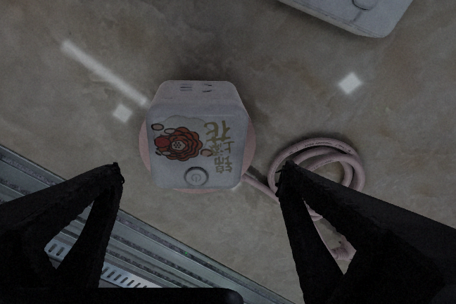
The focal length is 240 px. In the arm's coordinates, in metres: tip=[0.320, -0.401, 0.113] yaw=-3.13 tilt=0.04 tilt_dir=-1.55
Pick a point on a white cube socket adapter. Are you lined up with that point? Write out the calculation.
White cube socket adapter: at (217, 117)
Going straight down, the gripper lands at: (198, 149)
Error right in the picture ≈ 0.010 m
Error up in the picture ≈ 0.020 m
Picture right, in the arm's axes = (cos(yaw), sin(yaw)) = (cos(-3.13), sin(-3.13)) = (-1.000, -0.012)
Picture up, in the arm's axes = (-sin(yaw), cos(yaw)) = (0.012, -1.000)
Move = error right × picture right + error up × picture up = 0.010 × (-1.000, -0.012) + 0.020 × (0.012, -1.000) = (-0.010, -0.020) m
Target = tip + move = (0.320, -0.401) + (-0.010, -0.020) = (0.310, -0.421) m
Distance to move = √((-0.010)² + (-0.020)²) = 0.022 m
Lined up (within 0.02 m)? 0.022 ≥ 0.02, so no
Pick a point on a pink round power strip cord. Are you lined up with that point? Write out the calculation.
Pink round power strip cord: at (331, 154)
Going straight down, the gripper lands at: (198, 149)
Error right in the picture ≈ 0.129 m
Error up in the picture ≈ -0.054 m
Picture right, in the arm's axes = (cos(yaw), sin(yaw)) = (cos(-3.13), sin(-3.13)) = (-1.000, -0.012)
Picture up, in the arm's axes = (-sin(yaw), cos(yaw)) = (0.012, -1.000)
Move = error right × picture right + error up × picture up = 0.129 × (-1.000, -0.012) + (-0.054) × (0.012, -1.000) = (-0.130, 0.052) m
Target = tip + move = (0.320, -0.401) + (-0.130, 0.052) = (0.190, -0.349) m
Distance to move = √((-0.130)² + 0.052²) = 0.140 m
Lined up (within 0.02 m)? 0.140 ≥ 0.02, so no
